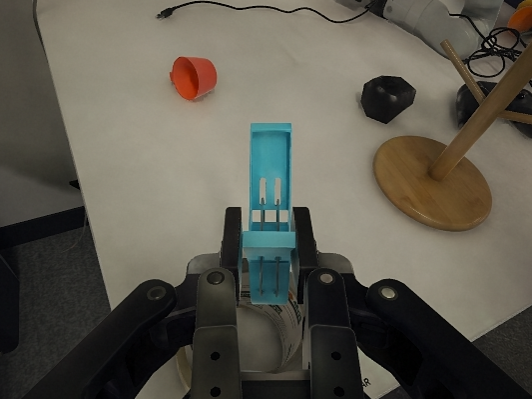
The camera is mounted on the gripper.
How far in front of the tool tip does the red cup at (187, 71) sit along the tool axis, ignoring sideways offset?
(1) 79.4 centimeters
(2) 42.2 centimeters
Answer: 2
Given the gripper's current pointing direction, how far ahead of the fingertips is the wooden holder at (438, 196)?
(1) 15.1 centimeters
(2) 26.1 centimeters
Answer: 2
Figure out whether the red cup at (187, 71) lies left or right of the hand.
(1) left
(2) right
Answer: 1
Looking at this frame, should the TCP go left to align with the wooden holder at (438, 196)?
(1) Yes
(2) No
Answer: 2
